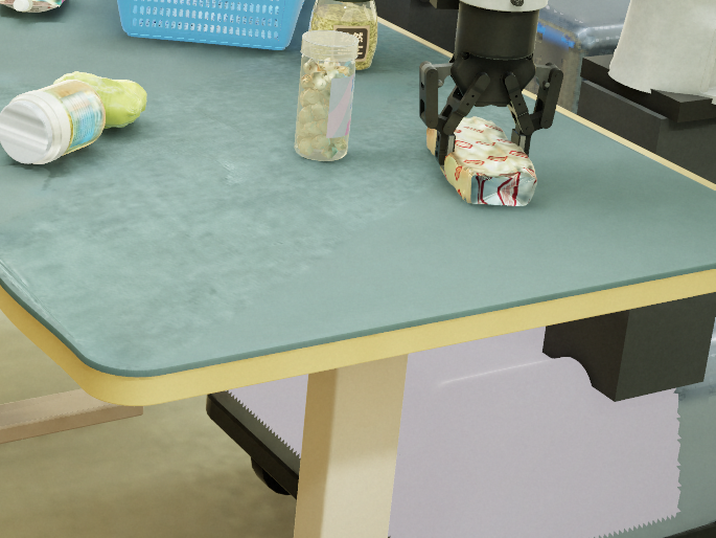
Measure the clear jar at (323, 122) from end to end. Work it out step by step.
Actual span ≈ 10.1 cm
Edge pixels: (321, 161), (328, 60)
Apparent span = √((328 − 321)² + (161 − 60)²) = 101 px
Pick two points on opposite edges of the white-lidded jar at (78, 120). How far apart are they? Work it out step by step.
Actual span ≈ 6.5 cm
Edge pixels: (62, 80), (88, 144)
Apparent span = √((88 − 62)² + (144 − 80)²) = 69 px
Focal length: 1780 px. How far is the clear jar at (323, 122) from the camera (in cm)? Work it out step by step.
Depth = focal length × actual span ÷ apparent span = 1780 × 10.1 ÷ 101 = 178.0 cm
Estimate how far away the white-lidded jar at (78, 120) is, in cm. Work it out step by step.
Depth = focal length × actual span ÷ apparent span = 1780 × 6.5 ÷ 69 = 167.7 cm
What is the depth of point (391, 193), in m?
1.669
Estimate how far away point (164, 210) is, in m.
1.581
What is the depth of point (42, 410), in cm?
271.2
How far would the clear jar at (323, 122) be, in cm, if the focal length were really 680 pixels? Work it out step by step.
Depth = focal length × actual span ÷ apparent span = 680 × 10.1 ÷ 101 = 68.0 cm
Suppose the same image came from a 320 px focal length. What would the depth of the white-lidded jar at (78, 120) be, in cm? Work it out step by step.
Depth = focal length × actual span ÷ apparent span = 320 × 6.5 ÷ 69 = 30.1 cm
